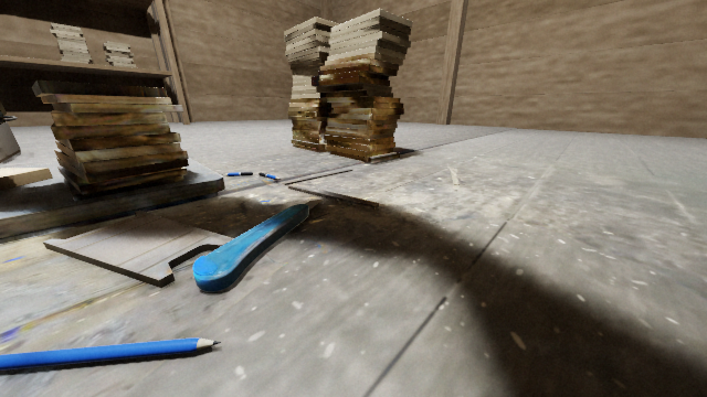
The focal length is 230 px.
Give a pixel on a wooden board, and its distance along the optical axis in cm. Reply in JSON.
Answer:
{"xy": [20, 174], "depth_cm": 33.6}

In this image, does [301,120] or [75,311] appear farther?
[301,120]

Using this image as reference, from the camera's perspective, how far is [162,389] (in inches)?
4.71

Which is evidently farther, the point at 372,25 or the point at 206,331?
the point at 372,25

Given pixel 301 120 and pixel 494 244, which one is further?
pixel 301 120

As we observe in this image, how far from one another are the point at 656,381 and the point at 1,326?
394 mm

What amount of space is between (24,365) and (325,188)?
0.343m

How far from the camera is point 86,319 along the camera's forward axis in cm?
15.9

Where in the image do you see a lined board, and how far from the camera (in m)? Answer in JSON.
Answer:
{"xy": [160, 249], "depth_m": 0.222}

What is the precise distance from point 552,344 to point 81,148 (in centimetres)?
48.8

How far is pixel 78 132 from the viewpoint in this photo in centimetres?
27.6

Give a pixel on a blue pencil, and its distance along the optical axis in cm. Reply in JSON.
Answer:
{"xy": [38, 357], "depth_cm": 12.6}

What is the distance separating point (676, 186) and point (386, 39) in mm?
648

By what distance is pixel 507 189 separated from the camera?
0.431 meters

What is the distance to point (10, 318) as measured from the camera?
15.9 cm

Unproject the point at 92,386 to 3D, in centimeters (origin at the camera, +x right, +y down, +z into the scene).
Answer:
(-13.5, 9.7, 12.1)

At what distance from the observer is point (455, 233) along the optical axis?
27.5 cm

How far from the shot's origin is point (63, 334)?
14.8cm

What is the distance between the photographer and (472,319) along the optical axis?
16.2cm

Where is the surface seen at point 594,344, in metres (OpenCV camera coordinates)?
(0.150, 0.091, 0.145)
